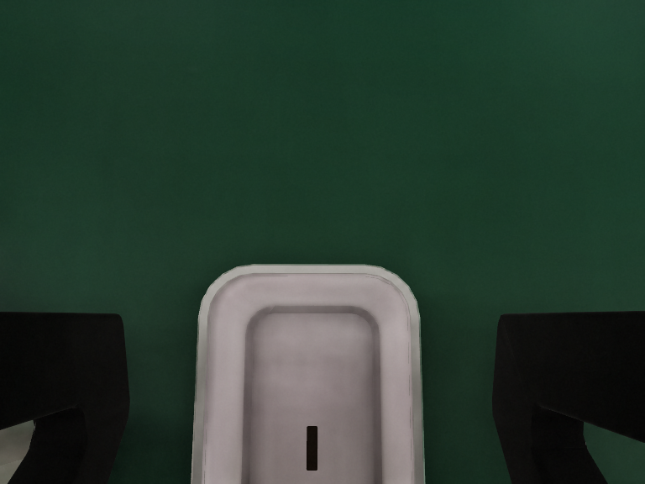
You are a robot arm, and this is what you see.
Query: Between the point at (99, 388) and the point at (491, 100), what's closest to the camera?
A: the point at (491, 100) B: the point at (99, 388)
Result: B
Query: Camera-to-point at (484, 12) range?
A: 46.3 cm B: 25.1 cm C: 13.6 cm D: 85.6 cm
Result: C
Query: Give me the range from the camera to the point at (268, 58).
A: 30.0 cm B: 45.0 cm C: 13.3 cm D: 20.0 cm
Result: C
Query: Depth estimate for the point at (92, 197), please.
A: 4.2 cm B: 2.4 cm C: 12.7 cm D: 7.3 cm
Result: C
